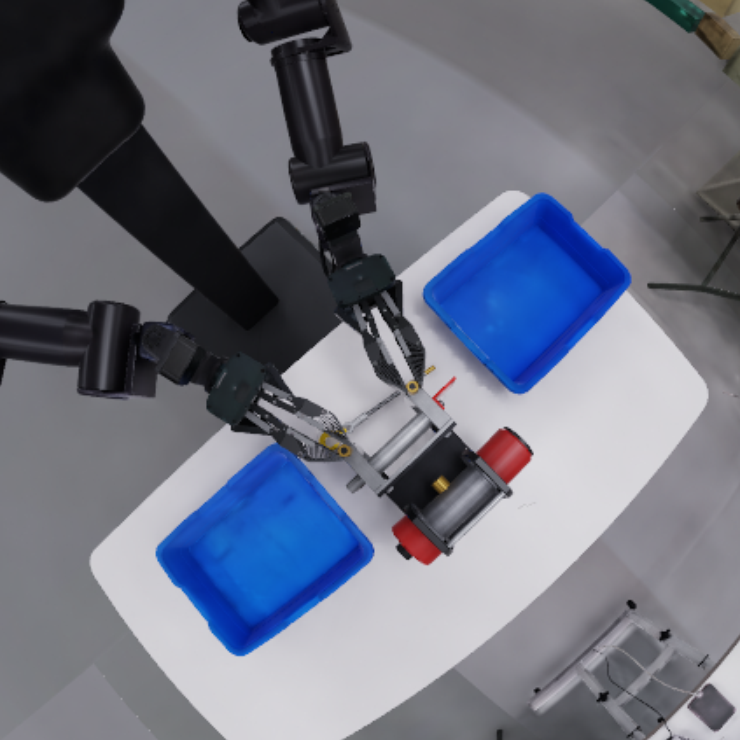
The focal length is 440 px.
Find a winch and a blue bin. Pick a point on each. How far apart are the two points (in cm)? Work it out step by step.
Winch: at (439, 516), depth ≈ 52.8 cm
Blue bin: at (487, 289), depth ≈ 77.3 cm
Difference across the image ≈ 34.6 cm
Depth difference = 77.3 - 52.8 = 24.5 cm
Distance = √(difference across the image² + depth difference²) = √(34.6² + 24.5²) = 42.4 cm
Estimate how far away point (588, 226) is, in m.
1.610
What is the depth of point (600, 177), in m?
1.663
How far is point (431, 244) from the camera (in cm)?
161.4
